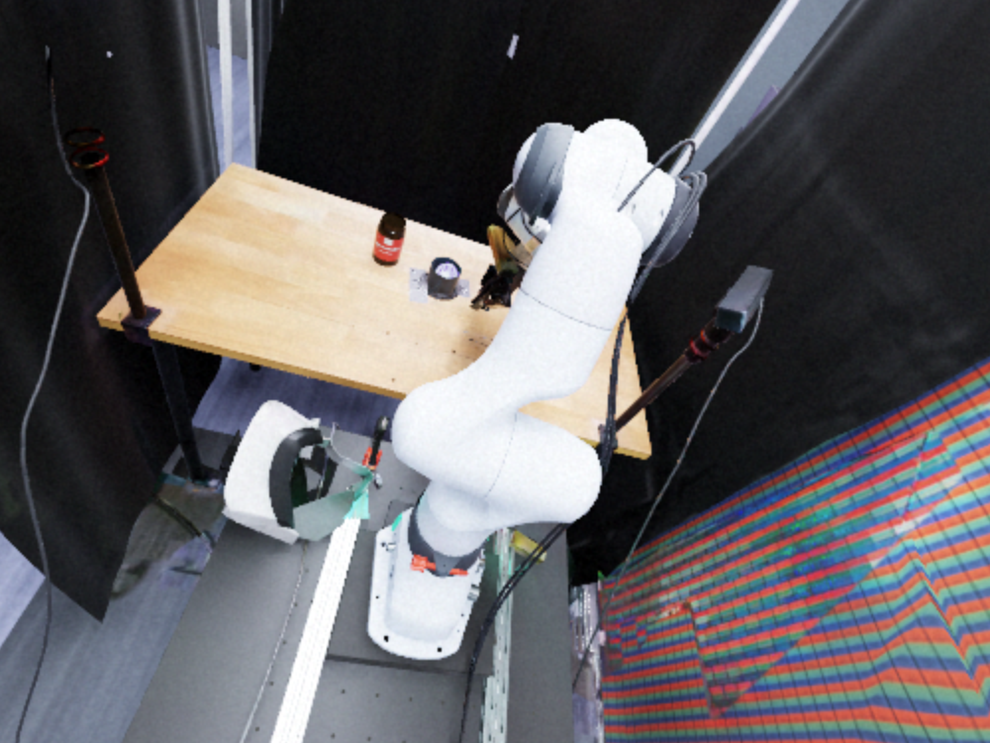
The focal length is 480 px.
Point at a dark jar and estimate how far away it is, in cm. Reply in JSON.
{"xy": [391, 242], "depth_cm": 118.3}
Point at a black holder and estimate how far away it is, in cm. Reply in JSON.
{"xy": [440, 292], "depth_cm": 123.8}
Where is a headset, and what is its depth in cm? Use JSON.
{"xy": [276, 452], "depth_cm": 70.3}
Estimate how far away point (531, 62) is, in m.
1.33
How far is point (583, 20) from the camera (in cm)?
123.9
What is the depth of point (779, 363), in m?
1.05
